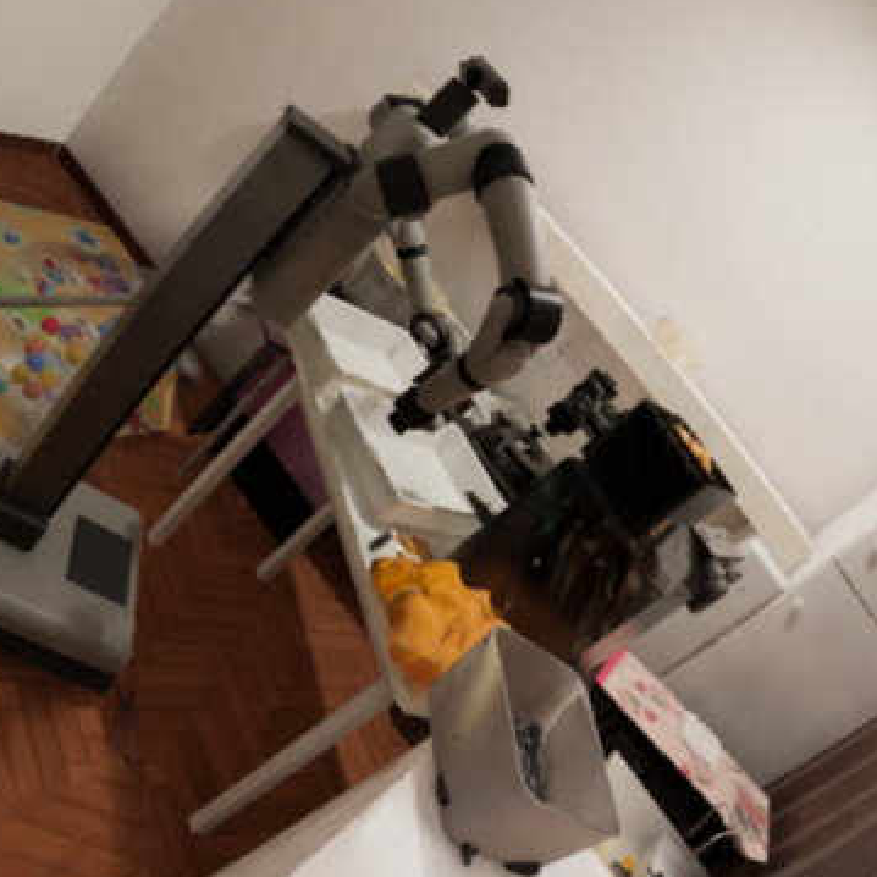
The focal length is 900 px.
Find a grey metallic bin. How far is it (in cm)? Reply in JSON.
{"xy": [487, 792], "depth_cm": 110.2}
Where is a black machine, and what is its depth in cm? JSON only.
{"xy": [545, 589], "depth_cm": 160.2}
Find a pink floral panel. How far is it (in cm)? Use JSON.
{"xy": [663, 707], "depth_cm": 201.3}
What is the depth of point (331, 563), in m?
2.95
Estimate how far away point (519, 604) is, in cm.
163.4
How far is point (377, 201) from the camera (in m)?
1.23
